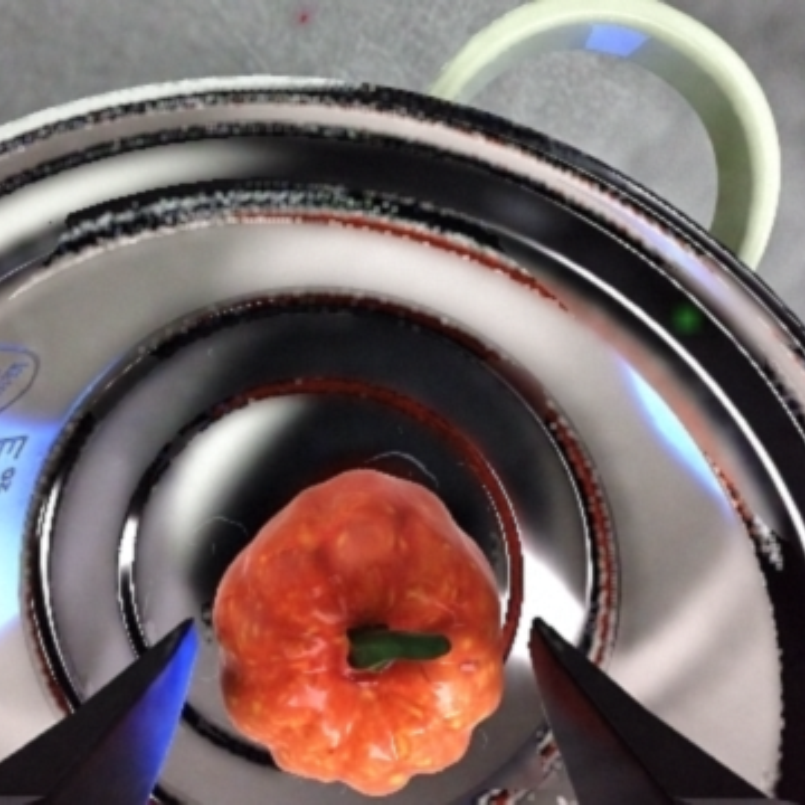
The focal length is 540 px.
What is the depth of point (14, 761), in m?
0.094
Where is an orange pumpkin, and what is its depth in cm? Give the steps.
Position in the image: (363, 600)
Opposite edges: (258, 534), (468, 744)
Apparent size = sqrt((468 - 258)^2 + (744 - 534)^2) = 297 px
Physical size: about 7.2 cm
Depth = focal length * physical size / apparent size = 540 * 7.2 / 297 = 13.1 cm
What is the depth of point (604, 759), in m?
0.104
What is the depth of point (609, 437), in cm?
14.7
